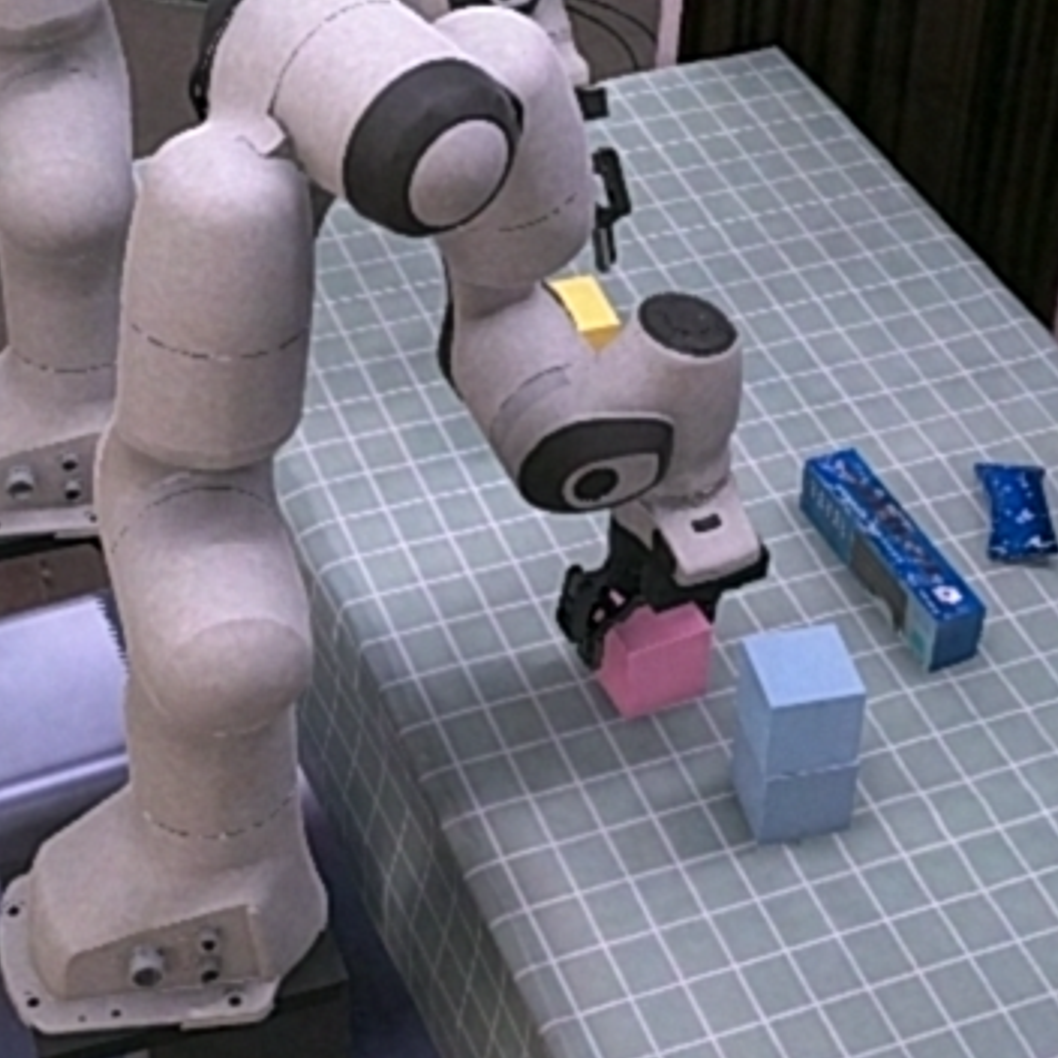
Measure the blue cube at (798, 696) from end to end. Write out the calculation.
Physical size ≈ 9.7 cm
Opposite edges: (788, 631), (811, 768)
Size in the image = sqrt((811 - 788)^2 + (768 - 631)^2) = 139 px
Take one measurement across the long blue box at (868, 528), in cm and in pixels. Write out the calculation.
Physical size ≈ 21.6 cm
Opposite edges: (811, 457), (971, 657)
Size in the image = sqrt((971 - 811)^2 + (657 - 457)^2) = 256 px
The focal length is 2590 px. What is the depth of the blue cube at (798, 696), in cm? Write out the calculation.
Depth = focal length * physical size / size in the image = 2590 * 9.7 / 139 = 180.7 cm
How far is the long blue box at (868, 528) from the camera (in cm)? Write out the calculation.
Depth = focal length * physical size / size in the image = 2590 * 21.6 / 256 = 218.5 cm
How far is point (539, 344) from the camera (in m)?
1.776
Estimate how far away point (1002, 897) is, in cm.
184.2
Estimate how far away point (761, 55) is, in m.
2.773
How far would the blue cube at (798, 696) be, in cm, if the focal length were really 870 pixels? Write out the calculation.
Depth = focal length * physical size / size in the image = 870 * 9.7 / 139 = 60.7 cm
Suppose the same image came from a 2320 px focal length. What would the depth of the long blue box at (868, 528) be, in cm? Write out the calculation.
Depth = focal length * physical size / size in the image = 2320 * 21.6 / 256 = 195.8 cm
